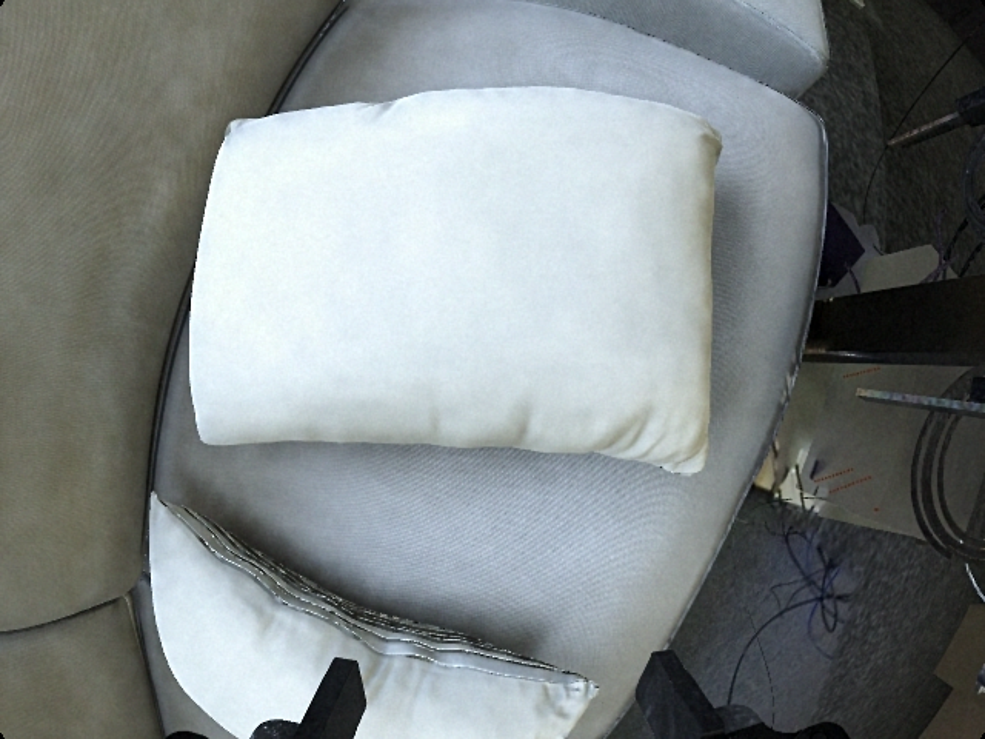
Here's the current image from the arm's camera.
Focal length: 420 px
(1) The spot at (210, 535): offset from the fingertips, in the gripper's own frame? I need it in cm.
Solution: left by 25.4 centimeters; down by 5.8 centimeters; forward by 18.6 centimeters
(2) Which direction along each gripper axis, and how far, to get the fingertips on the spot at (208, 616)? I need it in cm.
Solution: left by 22.9 centimeters; down by 10.7 centimeters; forward by 13.0 centimeters
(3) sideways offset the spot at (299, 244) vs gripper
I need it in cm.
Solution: left by 11.7 centimeters
